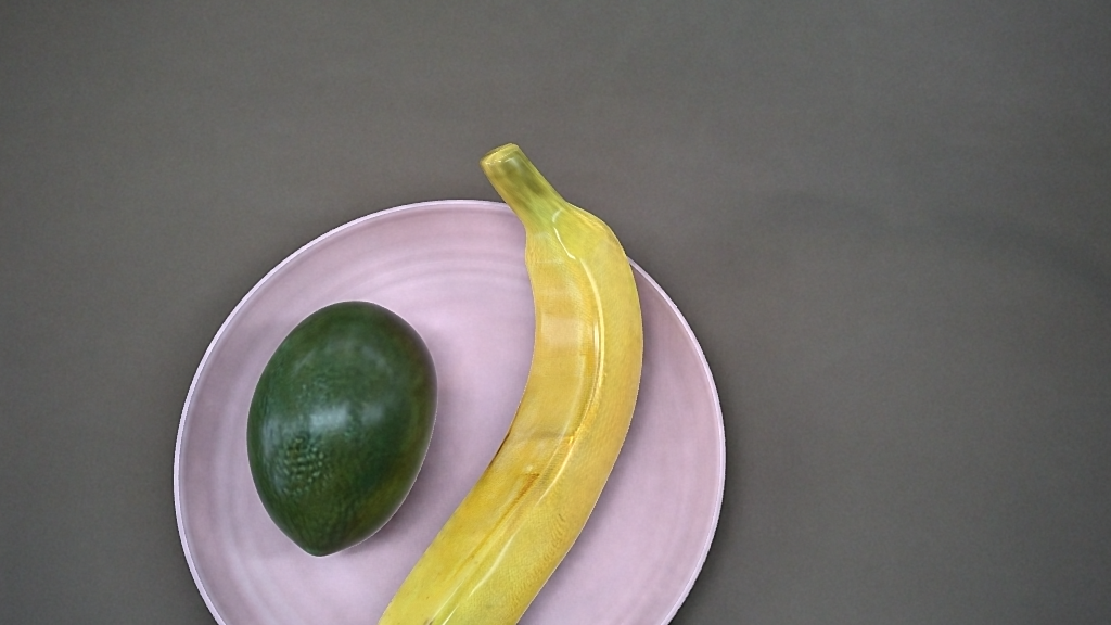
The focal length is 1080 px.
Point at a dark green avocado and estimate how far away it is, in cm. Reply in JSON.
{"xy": [353, 475], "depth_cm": 35.6}
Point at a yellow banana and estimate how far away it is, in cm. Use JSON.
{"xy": [590, 349], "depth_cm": 38.5}
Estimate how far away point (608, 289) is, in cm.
38.9
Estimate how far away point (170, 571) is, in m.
0.404
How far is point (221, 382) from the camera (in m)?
0.412
